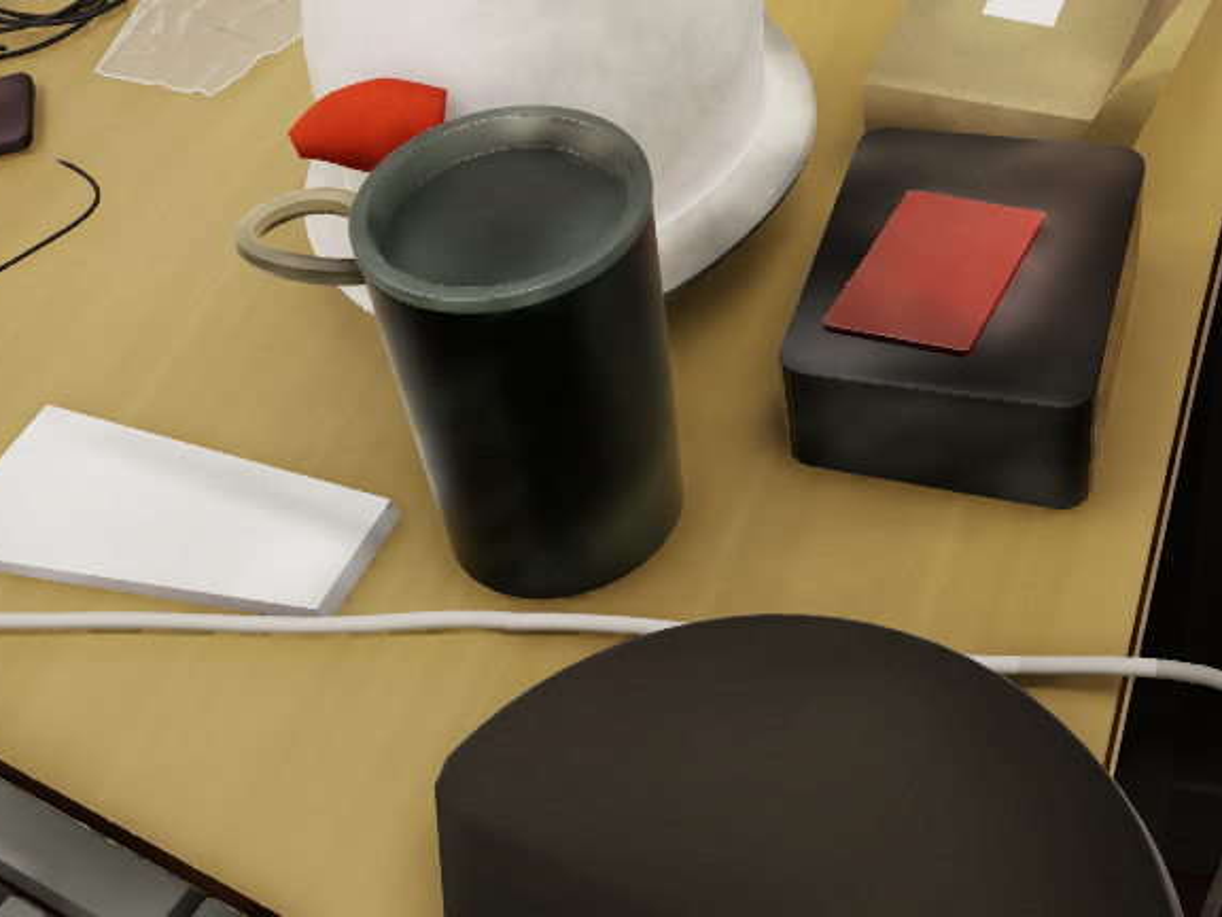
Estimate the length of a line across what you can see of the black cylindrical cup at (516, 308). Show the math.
Real size ≈ 14.1 cm
Endpoints: (401, 146), (674, 530)
Size in pixels = sqrt((674 - 401)^2 + (530 - 146)^2) = 471 px
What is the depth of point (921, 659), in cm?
45.3
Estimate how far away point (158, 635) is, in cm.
53.8
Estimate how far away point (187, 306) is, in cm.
64.5
